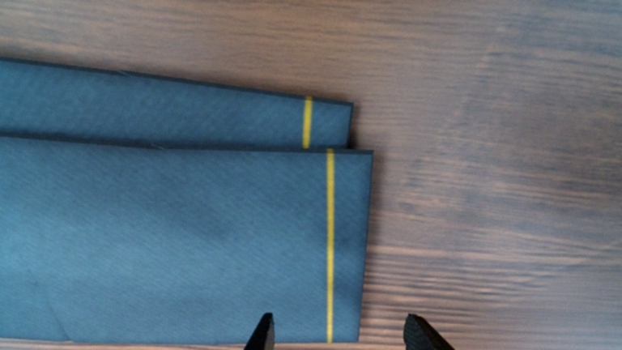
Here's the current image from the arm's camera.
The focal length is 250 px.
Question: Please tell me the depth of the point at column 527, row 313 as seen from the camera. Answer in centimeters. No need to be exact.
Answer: Approx. 14 cm

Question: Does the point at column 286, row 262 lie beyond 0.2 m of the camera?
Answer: No

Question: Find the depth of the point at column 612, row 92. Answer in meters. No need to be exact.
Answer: Approx. 0.09 m

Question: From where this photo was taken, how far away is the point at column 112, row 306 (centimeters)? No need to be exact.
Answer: Approx. 13 cm

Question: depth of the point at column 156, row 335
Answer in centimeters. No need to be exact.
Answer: Approx. 14 cm

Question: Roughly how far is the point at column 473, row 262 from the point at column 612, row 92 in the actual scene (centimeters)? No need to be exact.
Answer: Approx. 9 cm

